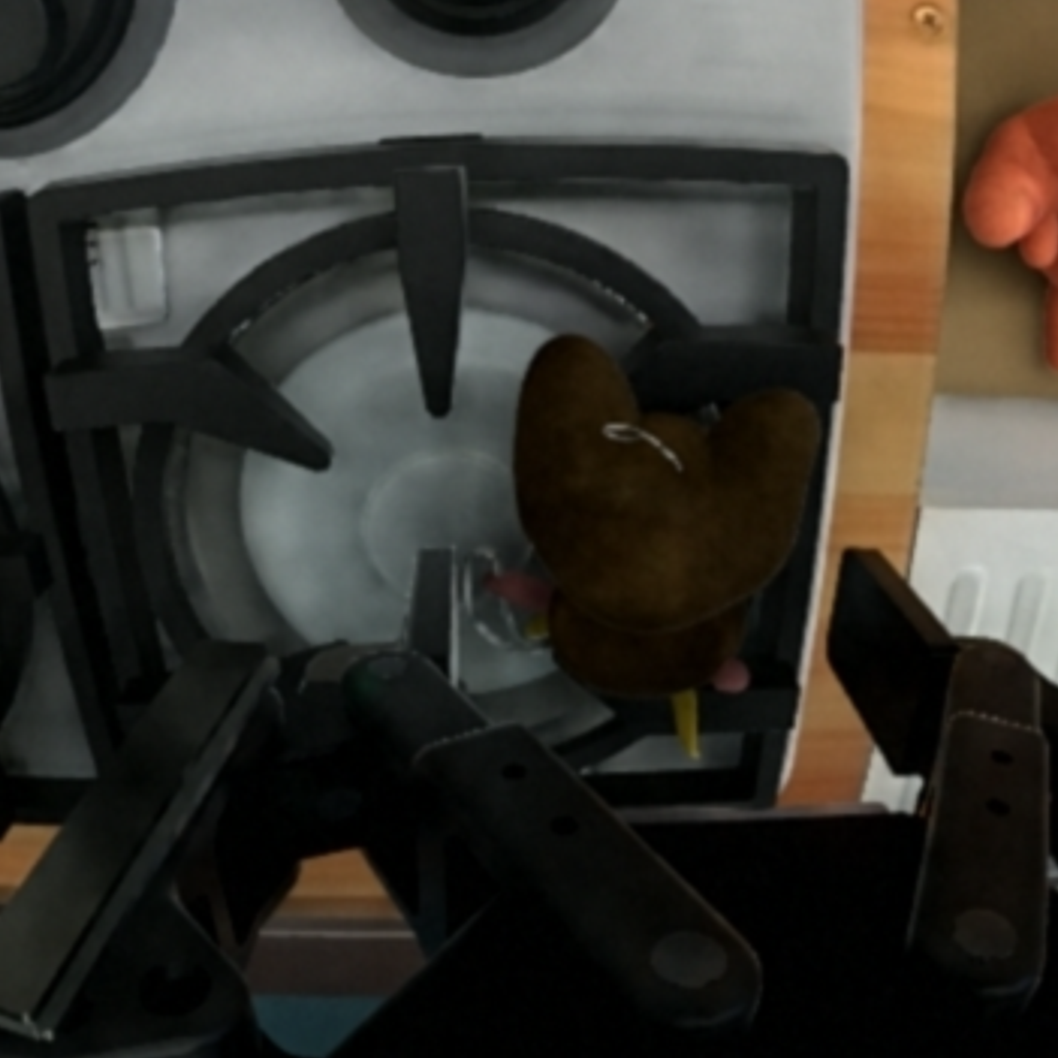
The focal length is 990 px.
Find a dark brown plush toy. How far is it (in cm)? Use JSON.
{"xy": [691, 541], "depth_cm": 13.2}
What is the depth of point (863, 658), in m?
0.148
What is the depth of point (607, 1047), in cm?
7.1
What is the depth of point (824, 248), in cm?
14.7
